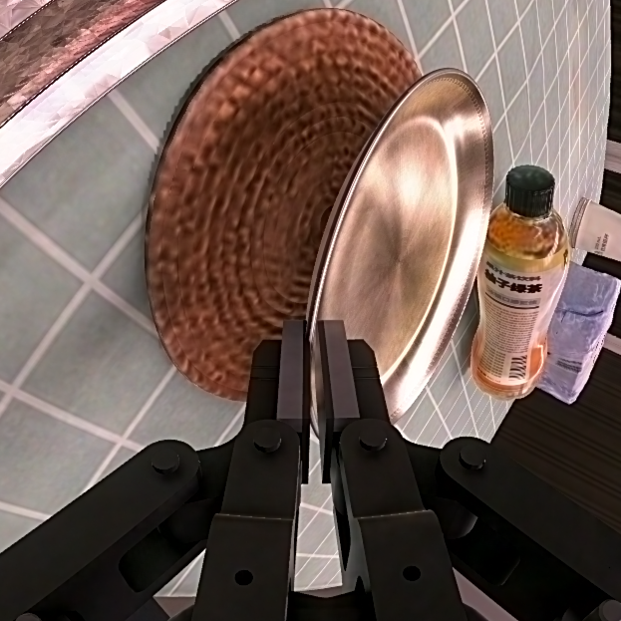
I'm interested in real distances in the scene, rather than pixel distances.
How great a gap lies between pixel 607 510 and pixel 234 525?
4.544 feet

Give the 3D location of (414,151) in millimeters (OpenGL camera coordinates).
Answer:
(35, 53, -154)

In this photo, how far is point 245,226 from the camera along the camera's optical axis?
152 mm

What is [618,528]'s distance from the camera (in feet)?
3.44

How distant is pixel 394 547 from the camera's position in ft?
0.21

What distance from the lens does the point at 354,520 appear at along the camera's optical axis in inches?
2.87

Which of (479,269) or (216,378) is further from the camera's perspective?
(479,269)

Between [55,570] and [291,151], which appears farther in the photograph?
[291,151]

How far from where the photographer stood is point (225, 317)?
162 mm

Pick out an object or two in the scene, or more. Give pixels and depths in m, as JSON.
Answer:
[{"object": "white paper cup", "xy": [610, 227], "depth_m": 0.546}, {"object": "orange drink bottle", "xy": [534, 282], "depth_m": 0.283}]

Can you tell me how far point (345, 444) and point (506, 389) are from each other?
0.33 metres

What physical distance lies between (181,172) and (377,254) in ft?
0.22

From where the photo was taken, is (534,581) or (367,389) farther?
(367,389)

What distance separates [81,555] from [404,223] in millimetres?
140

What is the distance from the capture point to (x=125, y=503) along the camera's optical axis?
0.07 meters

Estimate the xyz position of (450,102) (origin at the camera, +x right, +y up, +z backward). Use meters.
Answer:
(0.049, 0.072, -0.155)

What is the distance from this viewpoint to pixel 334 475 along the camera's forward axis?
3.73 inches

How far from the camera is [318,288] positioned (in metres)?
0.11
